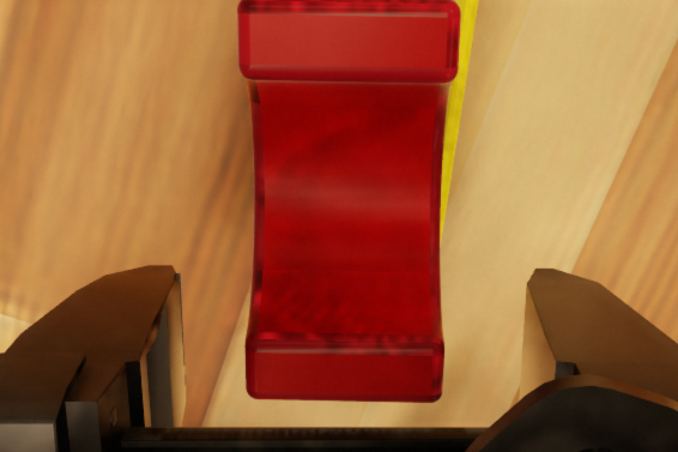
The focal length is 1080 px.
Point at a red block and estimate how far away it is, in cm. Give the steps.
Location: (346, 208)
Endpoints: (253, 201), (440, 201)
Span in the image = 440 − 253 = 187 px
Real span ≈ 2.9 cm
Distance from the camera = focal length × real span / span in the image = 1080 × 2.9 / 187 = 16.7 cm
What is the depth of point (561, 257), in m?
0.215
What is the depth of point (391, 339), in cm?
15.9
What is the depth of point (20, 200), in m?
0.212
